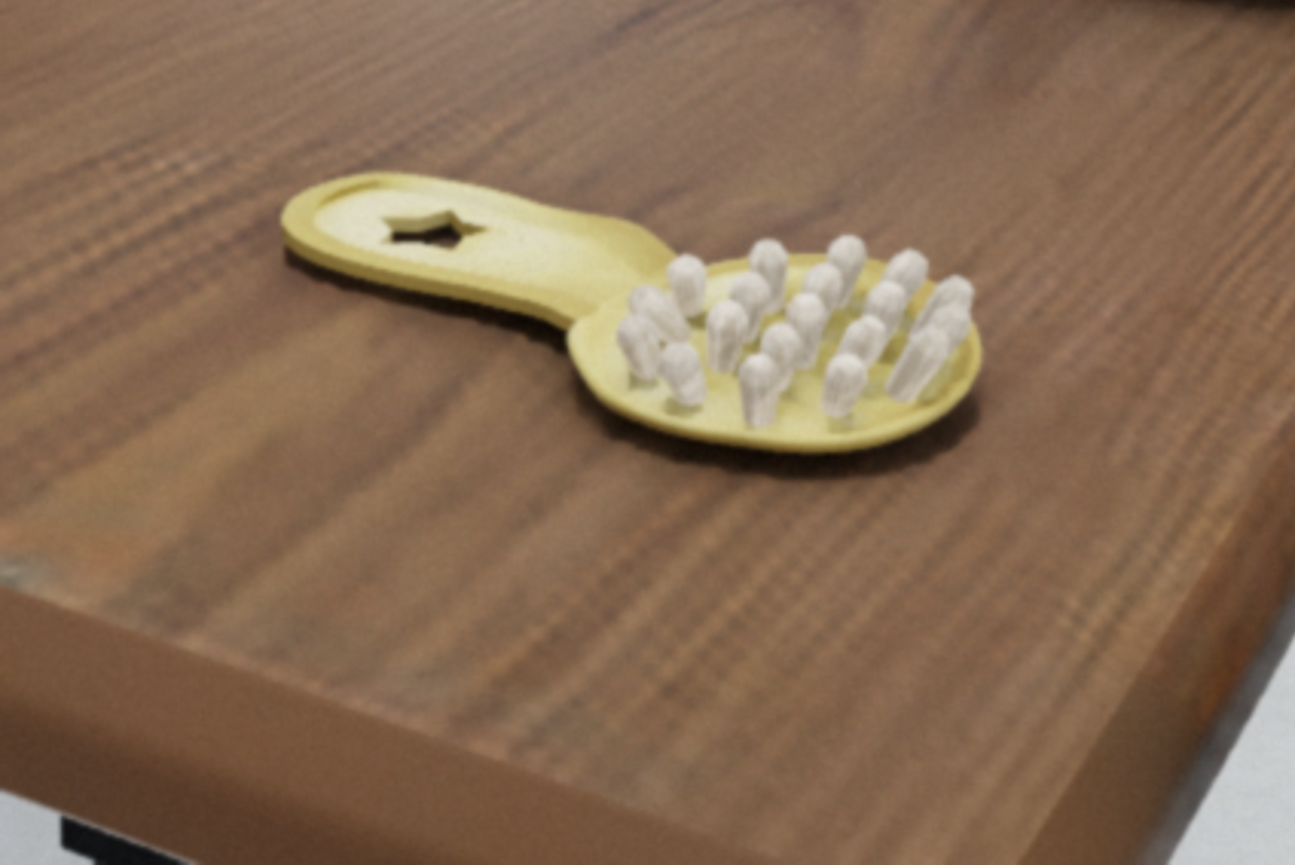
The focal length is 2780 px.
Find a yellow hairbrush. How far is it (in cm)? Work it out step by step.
Position in the image: (737, 349)
Endpoints: (379, 283), (979, 367)
Span in pixels = √((979 - 379)² + (367 - 283)²) = 606 px
Real span ≈ 8.5 cm
Distance = focal length × real span / span in pixels = 2780 × 8.5 / 606 = 39.0 cm
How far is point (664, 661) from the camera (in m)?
0.31
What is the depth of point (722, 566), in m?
0.33
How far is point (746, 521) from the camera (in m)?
0.34
